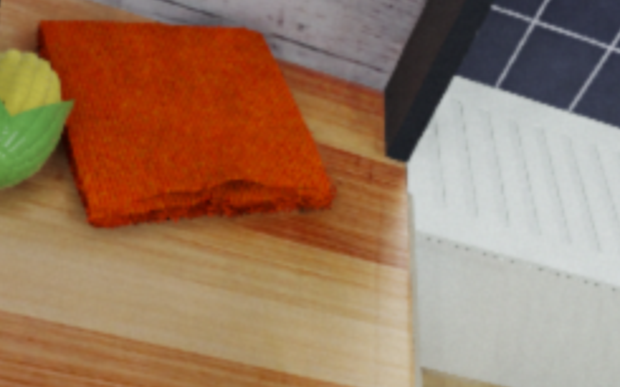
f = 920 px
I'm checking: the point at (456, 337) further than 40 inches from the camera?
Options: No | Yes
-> No
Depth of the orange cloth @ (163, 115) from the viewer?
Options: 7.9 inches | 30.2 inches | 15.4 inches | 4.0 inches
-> 15.4 inches
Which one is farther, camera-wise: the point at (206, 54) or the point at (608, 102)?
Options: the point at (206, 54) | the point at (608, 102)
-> the point at (608, 102)
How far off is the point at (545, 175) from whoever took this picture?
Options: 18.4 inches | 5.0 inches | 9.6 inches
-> 18.4 inches
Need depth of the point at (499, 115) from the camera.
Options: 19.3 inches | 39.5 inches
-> 19.3 inches
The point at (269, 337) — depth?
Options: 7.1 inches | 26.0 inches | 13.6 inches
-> 13.6 inches
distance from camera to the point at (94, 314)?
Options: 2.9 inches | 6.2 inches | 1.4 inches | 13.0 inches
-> 13.0 inches
